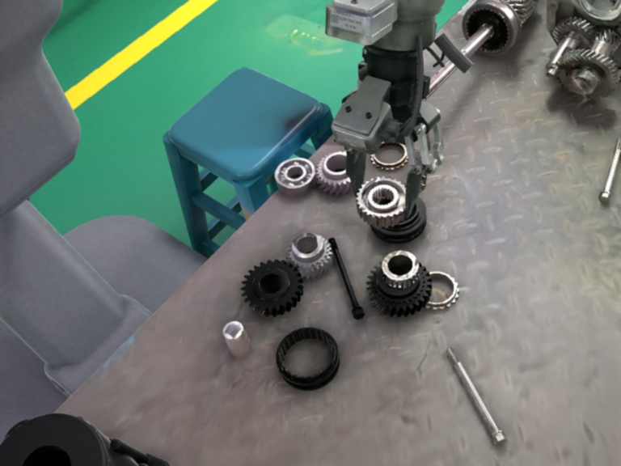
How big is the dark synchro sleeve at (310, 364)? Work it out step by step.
Real span ≈ 6.7 cm
Edges: (298, 328), (318, 389)
Apparent span = √((318 - 298)² + (389 - 328)²) = 64 px
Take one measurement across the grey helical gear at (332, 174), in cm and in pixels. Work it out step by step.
Real span ≈ 5.1 cm
Edges: (329, 155), (336, 194)
Apparent span = √((336 - 329)² + (194 - 155)²) = 40 px
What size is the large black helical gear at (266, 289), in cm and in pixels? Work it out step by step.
Real span ≈ 6.9 cm
Edges: (242, 296), (302, 279)
Apparent span = √((302 - 242)² + (296 - 279)²) = 62 px
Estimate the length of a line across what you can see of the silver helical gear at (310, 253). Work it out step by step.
Real span ≈ 5.2 cm
Edges: (295, 237), (326, 270)
Apparent span = √((326 - 295)² + (270 - 237)²) = 45 px
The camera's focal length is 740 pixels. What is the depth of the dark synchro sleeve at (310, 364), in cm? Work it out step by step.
Depth = focal length · real span / apparent span = 740 · 6.7 / 64 = 77.5 cm
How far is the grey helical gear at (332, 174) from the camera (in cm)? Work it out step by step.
Depth = focal length · real span / apparent span = 740 · 5.1 / 40 = 94.3 cm
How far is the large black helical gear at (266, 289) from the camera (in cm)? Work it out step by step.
Depth = focal length · real span / apparent span = 740 · 6.9 / 62 = 82.4 cm
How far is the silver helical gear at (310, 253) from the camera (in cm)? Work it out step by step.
Depth = focal length · real span / apparent span = 740 · 5.2 / 45 = 85.5 cm
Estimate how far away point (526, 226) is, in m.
0.856
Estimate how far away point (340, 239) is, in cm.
88.3
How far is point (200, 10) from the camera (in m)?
2.452
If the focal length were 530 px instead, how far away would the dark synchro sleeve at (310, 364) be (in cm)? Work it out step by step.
Depth = focal length · real span / apparent span = 530 · 6.7 / 64 = 55.5 cm
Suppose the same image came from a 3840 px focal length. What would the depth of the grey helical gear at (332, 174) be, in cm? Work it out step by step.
Depth = focal length · real span / apparent span = 3840 · 5.1 / 40 = 489.6 cm
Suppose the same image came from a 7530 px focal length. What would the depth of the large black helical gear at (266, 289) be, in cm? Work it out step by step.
Depth = focal length · real span / apparent span = 7530 · 6.9 / 62 = 838.0 cm
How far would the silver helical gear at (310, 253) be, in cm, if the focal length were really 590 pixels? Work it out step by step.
Depth = focal length · real span / apparent span = 590 · 5.2 / 45 = 68.2 cm
